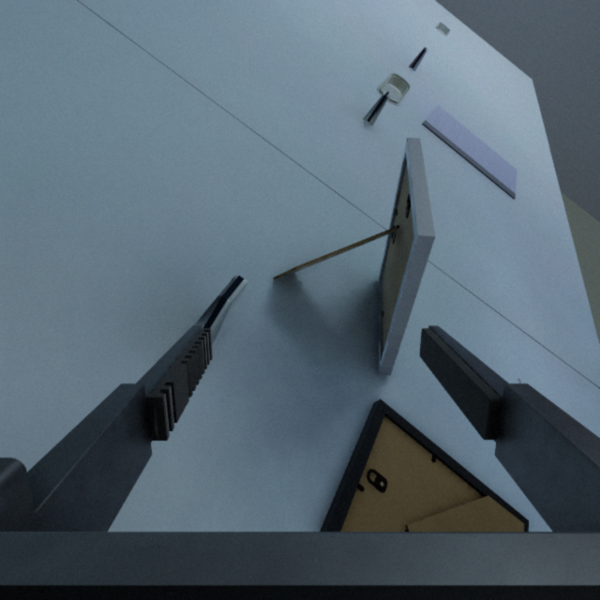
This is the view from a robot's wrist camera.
### With 200 millimeters more along my pointing direction, would I still be short of point <74, 305>?
No.

### With 100 millimeters more along my pointing direction, would I still be short of point <6, 434>?
No.

### With 460 millimeters more along my pointing direction, would I still be short of point <376, 333>?
No.

### how far left-right is point <74, 305> relative to the hand
Give it in millimetres.
left: 191

### how to center the jaws on point <6, 434>? left or right, up or down, how much
Give it in millimetres.
left: 196; down: 95

